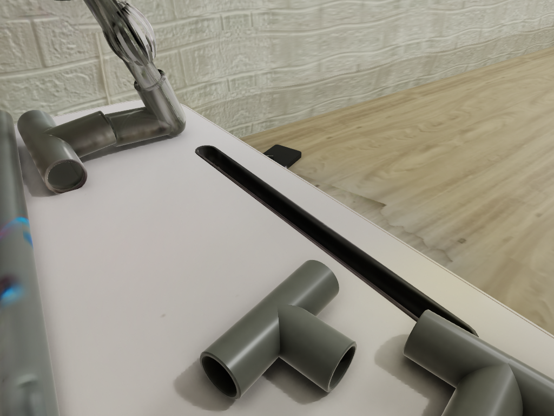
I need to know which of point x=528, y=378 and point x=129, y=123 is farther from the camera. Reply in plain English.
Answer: Point x=129, y=123 is further.
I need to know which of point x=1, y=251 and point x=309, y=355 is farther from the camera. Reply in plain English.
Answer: Point x=1, y=251 is further.
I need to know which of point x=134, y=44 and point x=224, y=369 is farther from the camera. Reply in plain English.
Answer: Point x=134, y=44 is further.
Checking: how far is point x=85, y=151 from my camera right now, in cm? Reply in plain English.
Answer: I'd estimate 35.6 centimetres.
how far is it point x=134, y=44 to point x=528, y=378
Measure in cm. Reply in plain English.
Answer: 33.6 centimetres or so.
